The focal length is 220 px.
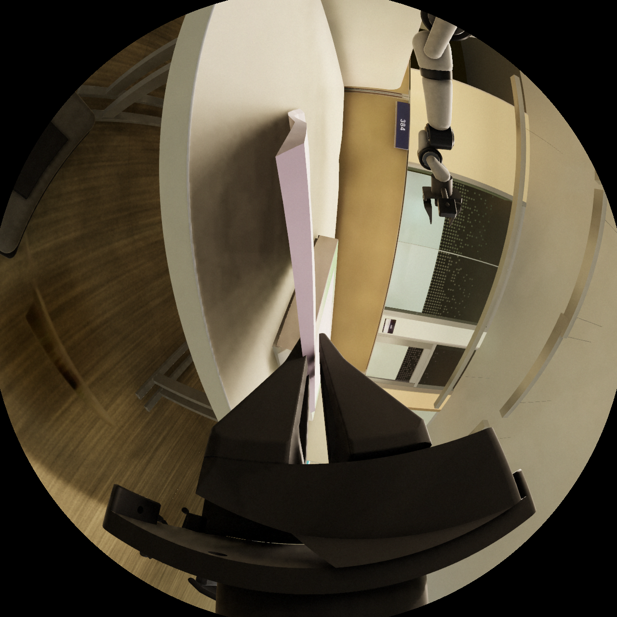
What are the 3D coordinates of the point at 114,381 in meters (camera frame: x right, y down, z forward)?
(-0.893, 0.335, 0.696)

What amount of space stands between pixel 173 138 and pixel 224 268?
97 millimetres

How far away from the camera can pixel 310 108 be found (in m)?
0.25

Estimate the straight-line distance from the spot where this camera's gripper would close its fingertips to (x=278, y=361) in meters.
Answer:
0.21

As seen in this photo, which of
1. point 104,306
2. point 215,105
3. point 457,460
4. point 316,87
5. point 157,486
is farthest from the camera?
point 157,486

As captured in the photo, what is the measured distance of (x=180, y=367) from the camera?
1.17 meters

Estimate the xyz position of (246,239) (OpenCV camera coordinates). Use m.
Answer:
(-0.052, -0.057, 0.172)

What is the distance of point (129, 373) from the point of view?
0.79 metres

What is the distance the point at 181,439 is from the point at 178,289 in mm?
1636

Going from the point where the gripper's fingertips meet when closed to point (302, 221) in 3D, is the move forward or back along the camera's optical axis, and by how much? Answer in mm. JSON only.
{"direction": "back", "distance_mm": 74}

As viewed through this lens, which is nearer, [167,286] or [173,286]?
[173,286]

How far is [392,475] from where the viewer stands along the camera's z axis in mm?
32

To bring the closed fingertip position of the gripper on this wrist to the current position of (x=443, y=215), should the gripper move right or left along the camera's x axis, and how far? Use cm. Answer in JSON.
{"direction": "right", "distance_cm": 30.0}

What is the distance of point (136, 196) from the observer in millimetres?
678

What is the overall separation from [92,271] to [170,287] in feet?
1.64

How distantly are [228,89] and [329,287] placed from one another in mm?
371

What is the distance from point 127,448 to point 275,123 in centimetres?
141.1

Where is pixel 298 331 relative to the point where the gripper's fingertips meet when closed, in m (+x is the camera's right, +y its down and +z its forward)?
(-0.016, 0.013, 0.180)

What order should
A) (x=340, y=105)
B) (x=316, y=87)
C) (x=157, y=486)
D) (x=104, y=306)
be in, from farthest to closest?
1. (x=157, y=486)
2. (x=104, y=306)
3. (x=340, y=105)
4. (x=316, y=87)

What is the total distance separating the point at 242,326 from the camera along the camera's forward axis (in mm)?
191

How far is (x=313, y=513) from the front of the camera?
0.093 ft

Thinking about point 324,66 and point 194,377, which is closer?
point 324,66

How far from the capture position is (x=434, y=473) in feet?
0.10

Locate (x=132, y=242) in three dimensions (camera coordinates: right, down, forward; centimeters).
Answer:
(-78.9, -29.5, 73.1)

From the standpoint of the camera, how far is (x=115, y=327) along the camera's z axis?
707 mm

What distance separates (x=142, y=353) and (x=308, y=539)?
1.22m
